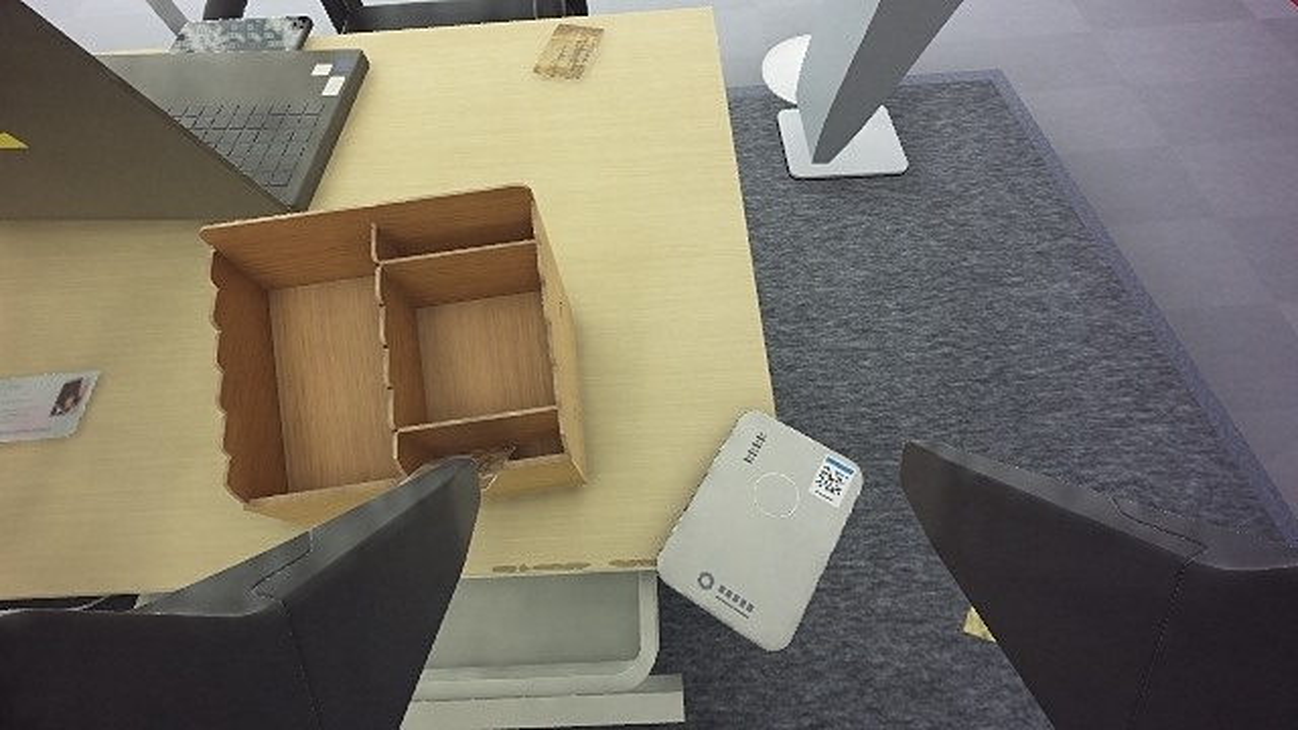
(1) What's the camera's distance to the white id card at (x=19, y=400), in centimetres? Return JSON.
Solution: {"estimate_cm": 40.3}
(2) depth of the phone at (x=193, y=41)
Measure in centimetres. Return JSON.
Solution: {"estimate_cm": 59.0}
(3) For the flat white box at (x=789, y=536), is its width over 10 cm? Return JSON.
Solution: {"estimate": false}
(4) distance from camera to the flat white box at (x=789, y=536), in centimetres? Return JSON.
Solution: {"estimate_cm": 31.4}
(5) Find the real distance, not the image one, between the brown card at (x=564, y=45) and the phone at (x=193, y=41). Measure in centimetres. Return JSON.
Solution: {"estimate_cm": 42.1}
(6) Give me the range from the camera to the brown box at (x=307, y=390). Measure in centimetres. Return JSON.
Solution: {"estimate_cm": 33.9}
